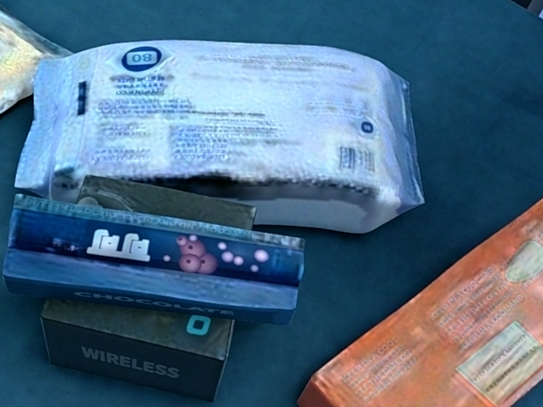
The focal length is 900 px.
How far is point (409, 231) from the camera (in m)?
0.644
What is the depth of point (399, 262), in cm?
63.1
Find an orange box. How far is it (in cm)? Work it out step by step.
Position in the image: (424, 368)
Endpoints: (424, 289), (519, 399)
Size in the image = √((519 − 424)² + (399 − 289)²) = 145 px
Actual size ≈ 8.6 cm
Distance from the camera = focal length × actual size ÷ size in the image = 900 × 8.6 ÷ 145 = 53.4 cm
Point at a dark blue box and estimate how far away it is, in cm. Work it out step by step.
Position in the image: (46, 257)
Endpoints: (8, 242), (298, 287)
Size in the image = √((298 − 8)² + (287 − 242)²) = 293 px
Actual size ≈ 16.1 cm
Distance from the camera = focal length × actual size ÷ size in the image = 900 × 16.1 ÷ 293 = 49.5 cm
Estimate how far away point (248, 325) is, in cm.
59.5
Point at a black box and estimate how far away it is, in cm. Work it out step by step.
Position in the image: (82, 335)
Endpoints: (42, 325), (226, 361)
Size in the image = √((226 − 42)² + (361 − 325)²) = 187 px
Actual size ≈ 10.6 cm
Distance from the camera = focal length × actual size ÷ size in the image = 900 × 10.6 ÷ 187 = 51.0 cm
